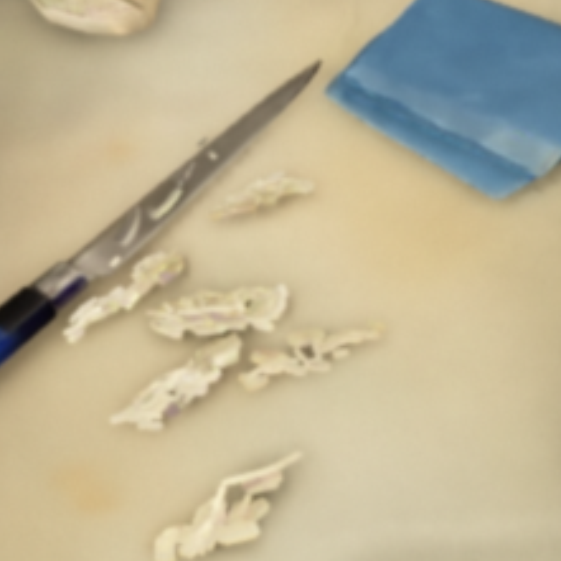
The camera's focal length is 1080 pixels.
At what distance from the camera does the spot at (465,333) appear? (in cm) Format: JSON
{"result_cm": 50.5}
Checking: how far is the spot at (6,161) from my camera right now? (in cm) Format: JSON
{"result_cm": 63.0}
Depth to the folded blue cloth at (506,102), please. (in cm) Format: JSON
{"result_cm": 58.7}
